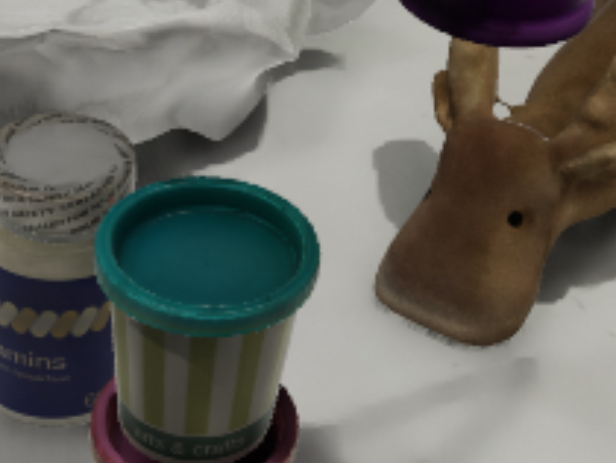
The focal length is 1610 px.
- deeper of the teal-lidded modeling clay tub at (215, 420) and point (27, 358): Point (27, 358).
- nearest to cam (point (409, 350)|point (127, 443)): Point (127, 443).
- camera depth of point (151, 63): 53.0 centimeters.
